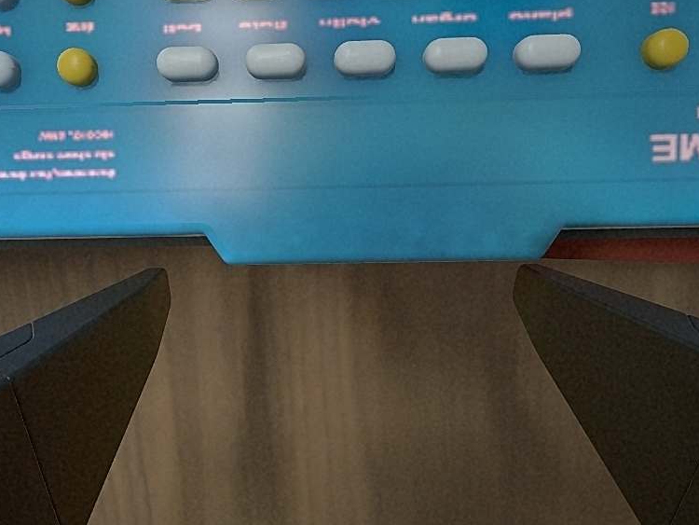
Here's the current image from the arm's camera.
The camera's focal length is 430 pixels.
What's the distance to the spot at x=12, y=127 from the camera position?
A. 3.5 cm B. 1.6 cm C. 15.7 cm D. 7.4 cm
D. 7.4 cm

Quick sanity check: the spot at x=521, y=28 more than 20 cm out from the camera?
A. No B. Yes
A. No

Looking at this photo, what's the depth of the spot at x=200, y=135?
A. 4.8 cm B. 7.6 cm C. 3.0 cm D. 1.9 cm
B. 7.6 cm

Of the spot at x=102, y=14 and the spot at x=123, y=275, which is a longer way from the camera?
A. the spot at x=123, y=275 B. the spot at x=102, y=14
A. the spot at x=123, y=275

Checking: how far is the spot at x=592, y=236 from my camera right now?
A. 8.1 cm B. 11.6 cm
B. 11.6 cm

